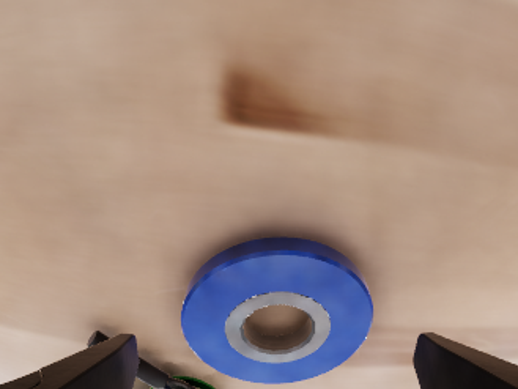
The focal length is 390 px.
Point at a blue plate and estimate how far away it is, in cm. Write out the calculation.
Pixel: (333, 326)
Edges: (181, 310), (373, 310)
Apparent span = 373 - 181 = 192 px
True span ≈ 6.1 cm
Distance from the camera = focal length * true span / apparent span = 390 * 6.1 / 192 = 12.4 cm
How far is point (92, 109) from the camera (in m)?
0.10
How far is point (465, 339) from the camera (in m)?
0.14
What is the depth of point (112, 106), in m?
0.10
